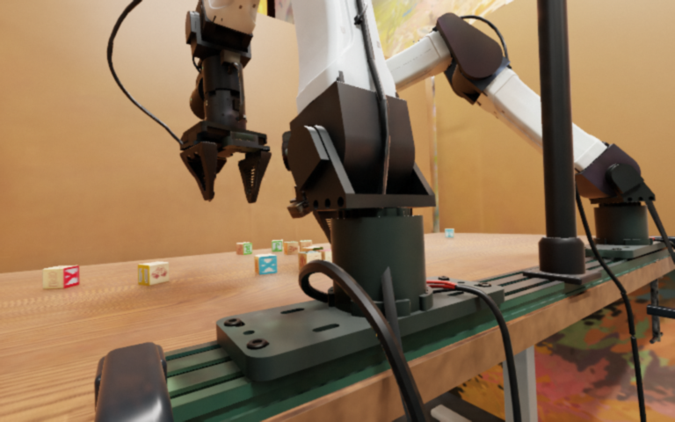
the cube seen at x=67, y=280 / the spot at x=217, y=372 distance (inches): 18.3
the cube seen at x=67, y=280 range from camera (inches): 18.3
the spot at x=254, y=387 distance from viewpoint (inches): 5.5
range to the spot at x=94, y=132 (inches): 30.6
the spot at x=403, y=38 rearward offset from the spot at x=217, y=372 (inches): 58.2
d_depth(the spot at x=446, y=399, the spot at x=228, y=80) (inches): 37.2
